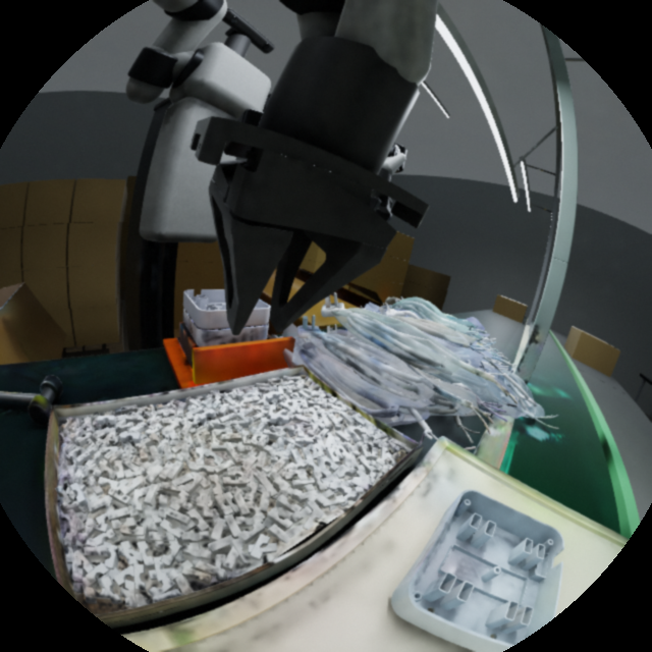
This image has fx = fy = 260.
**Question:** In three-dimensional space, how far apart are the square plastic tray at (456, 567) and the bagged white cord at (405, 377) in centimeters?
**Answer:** 19.7

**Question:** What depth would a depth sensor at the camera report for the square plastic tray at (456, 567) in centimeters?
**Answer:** 9.5

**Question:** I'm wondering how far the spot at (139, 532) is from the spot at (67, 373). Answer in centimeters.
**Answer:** 25.3

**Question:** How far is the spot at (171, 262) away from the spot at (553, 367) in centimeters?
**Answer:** 131.4

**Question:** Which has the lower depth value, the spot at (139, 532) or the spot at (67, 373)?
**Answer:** spot at (139, 532)

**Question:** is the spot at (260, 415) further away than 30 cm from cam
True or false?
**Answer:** False

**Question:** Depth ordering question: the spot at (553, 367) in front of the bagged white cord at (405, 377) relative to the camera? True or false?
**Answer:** False

